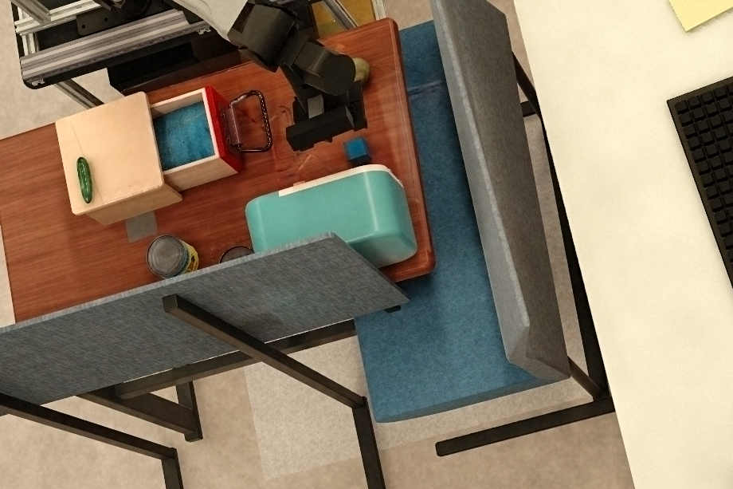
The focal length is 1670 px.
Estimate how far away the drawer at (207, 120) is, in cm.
257.8
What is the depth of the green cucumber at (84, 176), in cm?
259.4
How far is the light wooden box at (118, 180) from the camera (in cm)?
257.7
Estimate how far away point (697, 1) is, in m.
2.390
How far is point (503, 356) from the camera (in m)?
2.608
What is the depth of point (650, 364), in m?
2.306
